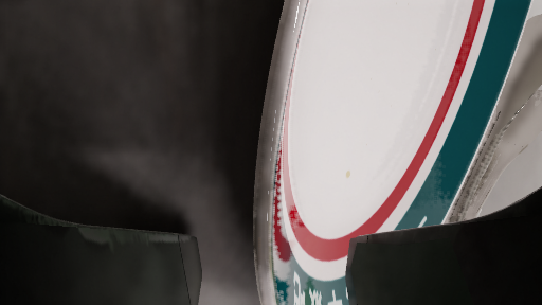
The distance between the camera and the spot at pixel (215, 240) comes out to 13 centimetres.
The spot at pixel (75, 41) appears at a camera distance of 8 centimetres.
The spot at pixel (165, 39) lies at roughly 9 centimetres from the camera.
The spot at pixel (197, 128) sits 11 centimetres from the camera.
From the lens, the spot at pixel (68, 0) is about 8 centimetres away.
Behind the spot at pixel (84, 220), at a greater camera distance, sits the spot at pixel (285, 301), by 3 centimetres.
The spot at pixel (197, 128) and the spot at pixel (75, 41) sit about 4 centimetres from each other.
